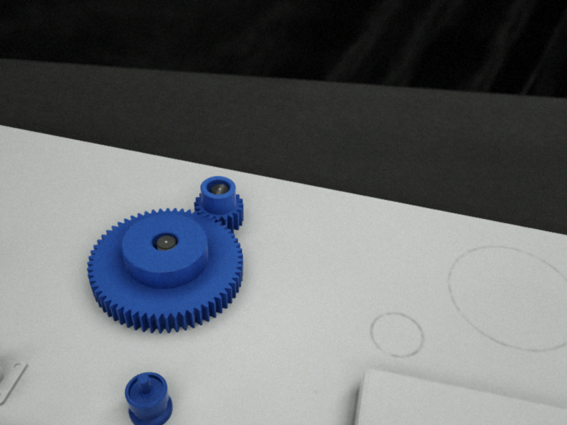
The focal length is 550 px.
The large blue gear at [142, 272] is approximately 62 mm in width.
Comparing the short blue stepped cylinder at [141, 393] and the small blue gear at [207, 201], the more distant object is the small blue gear.
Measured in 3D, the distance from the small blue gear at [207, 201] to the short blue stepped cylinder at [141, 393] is 95 mm.
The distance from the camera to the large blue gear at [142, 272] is 214 mm.
